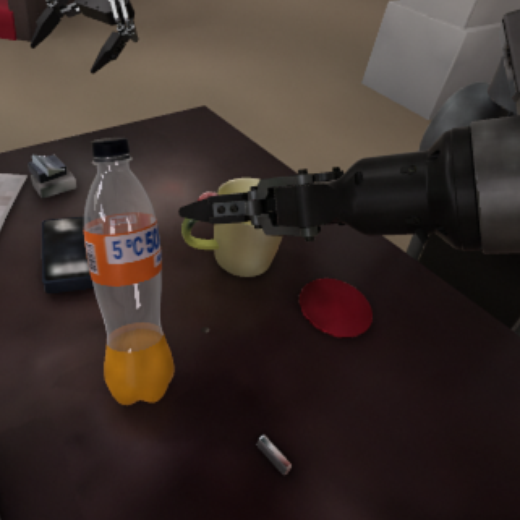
Question: What does the clear bottle @ (133, 315) measure across?
(a) 5.9 cm (b) 3.7 cm
Answer: a

Question: What's the physical length of the clear bottle @ (133, 315)?
(a) 72.1 cm (b) 32.2 cm (c) 21.5 cm (d) 48.2 cm
Answer: c

